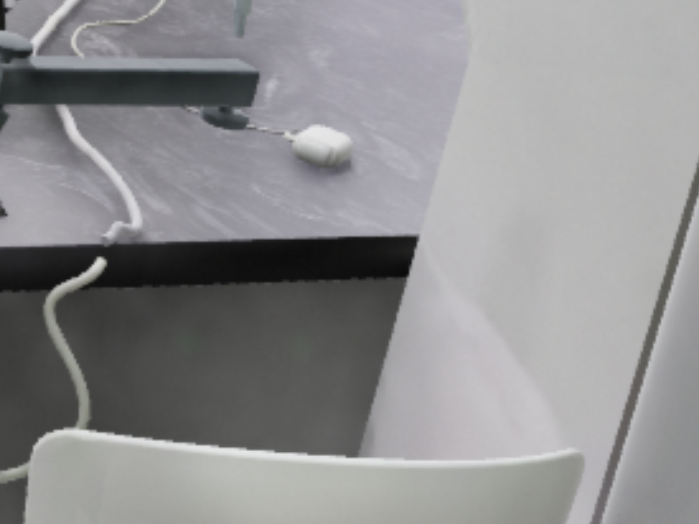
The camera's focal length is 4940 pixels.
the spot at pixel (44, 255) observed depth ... 373 cm
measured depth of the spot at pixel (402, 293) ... 404 cm
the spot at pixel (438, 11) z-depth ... 465 cm
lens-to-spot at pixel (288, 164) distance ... 408 cm
